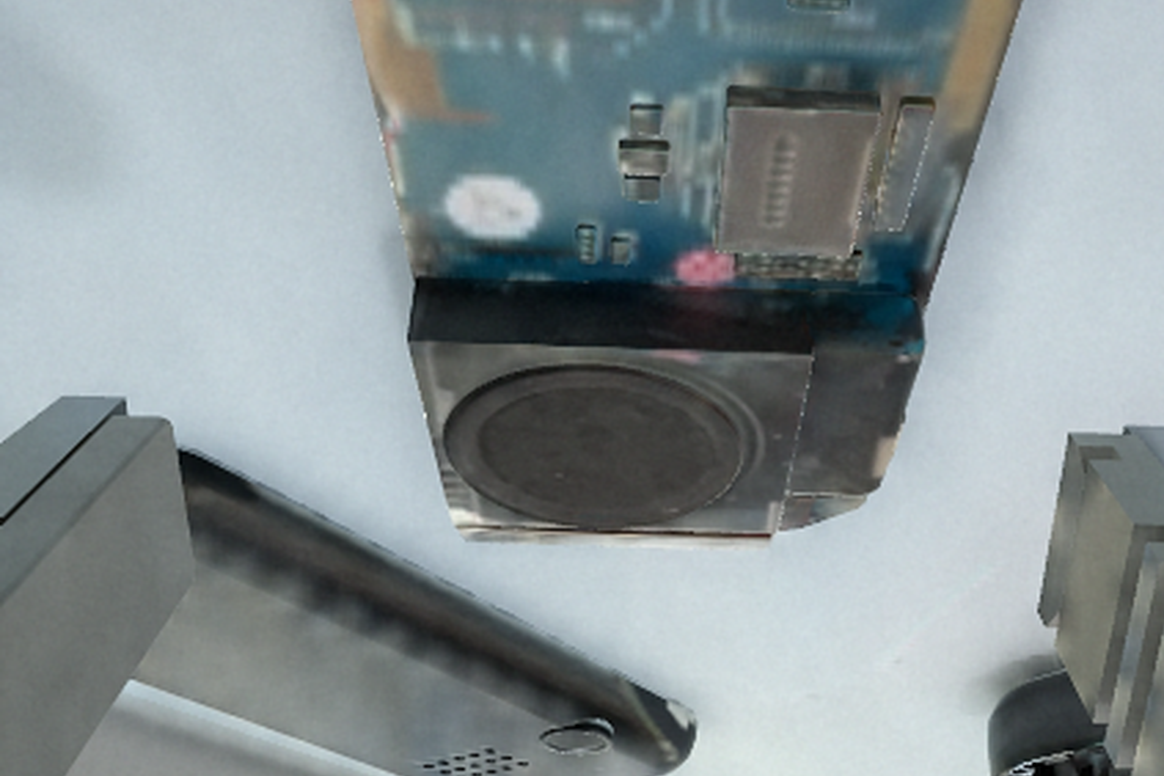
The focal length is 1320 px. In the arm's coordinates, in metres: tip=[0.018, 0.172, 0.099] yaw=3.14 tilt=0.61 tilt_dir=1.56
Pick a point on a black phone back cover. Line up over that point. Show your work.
Black phone back cover: at (350, 672)
Spot straight below the gripper: (640, 217)
Error right in the picture ~ -0.033 m
Error up in the picture ~ -0.074 m
Picture right, in the arm's axes = (cos(yaw), sin(yaw)) = (cos(3.14), sin(3.14)) = (-1.000, 0.002)
Picture up, in the arm's axes = (-sin(yaw), cos(yaw)) = (-0.002, -1.000)
Move = error right * picture right + error up * picture up = -0.033 * (-1.000, 0.002) + (-0.074) * (-0.002, -1.000) = (0.033, 0.074) m
New position = tip + move = (0.018, 0.172) + (0.033, 0.074) = (0.051, 0.246) m
Length of the move = sqrt(0.033**2 + 0.074**2) = 0.081 m
Lined up already (within 0.02 m)? 0.081 >= 0.02, so no
